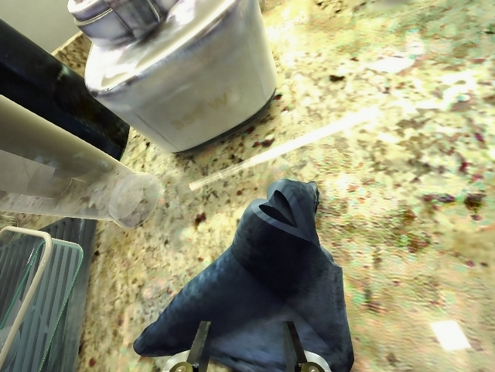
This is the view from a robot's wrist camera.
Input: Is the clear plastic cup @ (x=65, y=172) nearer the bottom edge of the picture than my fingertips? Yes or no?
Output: No
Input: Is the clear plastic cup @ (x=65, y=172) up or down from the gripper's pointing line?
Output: up
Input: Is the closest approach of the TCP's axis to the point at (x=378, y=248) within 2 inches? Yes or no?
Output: No
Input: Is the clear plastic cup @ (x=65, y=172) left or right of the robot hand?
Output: left
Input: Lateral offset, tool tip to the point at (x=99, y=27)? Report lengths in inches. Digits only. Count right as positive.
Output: -5.7
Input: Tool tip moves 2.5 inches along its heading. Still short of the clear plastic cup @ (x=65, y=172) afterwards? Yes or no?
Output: No
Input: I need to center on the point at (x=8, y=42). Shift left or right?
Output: left
